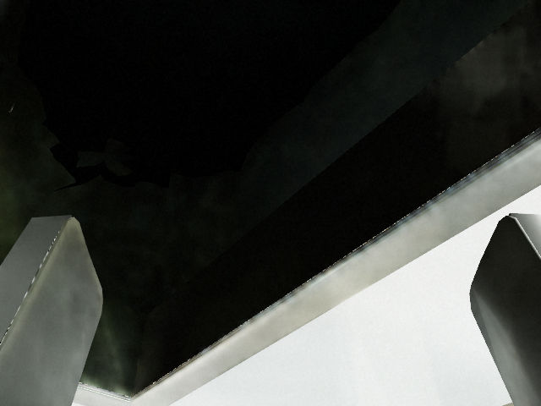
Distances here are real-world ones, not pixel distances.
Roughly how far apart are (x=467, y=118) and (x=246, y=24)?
0.990 feet

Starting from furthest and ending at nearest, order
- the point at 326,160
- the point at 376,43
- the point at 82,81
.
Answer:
the point at 82,81 > the point at 376,43 > the point at 326,160

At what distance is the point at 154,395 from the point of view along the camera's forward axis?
239mm

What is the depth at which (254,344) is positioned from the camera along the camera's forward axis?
0.205m

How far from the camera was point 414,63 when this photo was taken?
0.345m

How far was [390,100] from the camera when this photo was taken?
13.40 inches

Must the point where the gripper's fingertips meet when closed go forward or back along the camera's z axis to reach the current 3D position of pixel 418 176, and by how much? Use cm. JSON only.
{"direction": "forward", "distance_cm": 7.5}

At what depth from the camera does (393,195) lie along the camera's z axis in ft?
0.531

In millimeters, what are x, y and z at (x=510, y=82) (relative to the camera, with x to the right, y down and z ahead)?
(75, -38, 145)

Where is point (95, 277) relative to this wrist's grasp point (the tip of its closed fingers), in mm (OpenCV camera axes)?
(-33, 8, -3)

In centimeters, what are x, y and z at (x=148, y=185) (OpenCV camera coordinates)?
(-13.0, -1.9, 49.3)

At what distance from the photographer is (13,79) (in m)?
0.419

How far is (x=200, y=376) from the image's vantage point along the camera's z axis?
0.740 ft

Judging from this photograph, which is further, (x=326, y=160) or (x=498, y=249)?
(x=326, y=160)

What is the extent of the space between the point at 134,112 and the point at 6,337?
0.447m

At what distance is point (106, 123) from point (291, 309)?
0.367 meters

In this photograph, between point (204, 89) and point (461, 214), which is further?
point (204, 89)

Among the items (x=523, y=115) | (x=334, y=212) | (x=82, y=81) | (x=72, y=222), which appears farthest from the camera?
(x=82, y=81)

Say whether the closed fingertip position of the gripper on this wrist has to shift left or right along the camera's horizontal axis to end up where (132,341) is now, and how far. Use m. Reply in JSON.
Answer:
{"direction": "left", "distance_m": 0.083}

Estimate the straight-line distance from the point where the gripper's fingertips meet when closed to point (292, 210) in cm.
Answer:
12.8

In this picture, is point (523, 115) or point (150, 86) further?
point (150, 86)

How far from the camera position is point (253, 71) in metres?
0.442

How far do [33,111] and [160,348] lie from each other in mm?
299

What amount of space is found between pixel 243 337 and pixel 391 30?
11.98 inches

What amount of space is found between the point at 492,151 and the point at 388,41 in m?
0.280

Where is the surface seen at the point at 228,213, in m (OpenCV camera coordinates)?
(-0.043, 0.011, 0.472)

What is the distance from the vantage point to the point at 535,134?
0.423 feet
